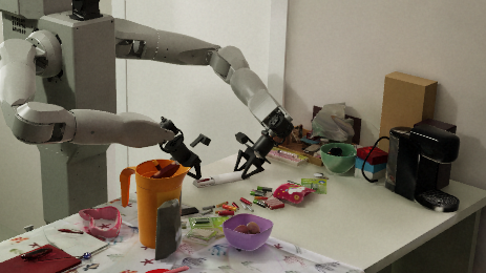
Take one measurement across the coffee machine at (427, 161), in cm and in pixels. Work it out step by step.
Real size ≈ 26.0 cm
Opposite edges: (427, 206), (428, 125)
Apparent size = √((428 − 427)² + (206 − 125)²) = 81 px
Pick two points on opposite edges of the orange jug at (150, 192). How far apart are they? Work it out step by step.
Real size ≈ 24.6 cm
Opposite edges: (139, 242), (158, 158)
Apparent size = √((158 − 139)² + (242 − 158)²) = 86 px
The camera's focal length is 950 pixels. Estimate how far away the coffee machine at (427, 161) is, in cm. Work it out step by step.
Distance from the camera = focal length × real size ÷ apparent size = 950 × 26.0 ÷ 81 = 304.9 cm
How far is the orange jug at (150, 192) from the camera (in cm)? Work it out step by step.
Distance from the camera = focal length × real size ÷ apparent size = 950 × 24.6 ÷ 86 = 271.7 cm
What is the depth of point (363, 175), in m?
3.173
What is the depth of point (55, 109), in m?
2.744
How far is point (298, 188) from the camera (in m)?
3.064
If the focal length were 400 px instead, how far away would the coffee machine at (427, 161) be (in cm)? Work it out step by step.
Distance from the camera = focal length × real size ÷ apparent size = 400 × 26.0 ÷ 81 = 128.4 cm
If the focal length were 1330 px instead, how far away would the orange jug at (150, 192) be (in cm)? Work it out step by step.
Distance from the camera = focal length × real size ÷ apparent size = 1330 × 24.6 ÷ 86 = 380.4 cm
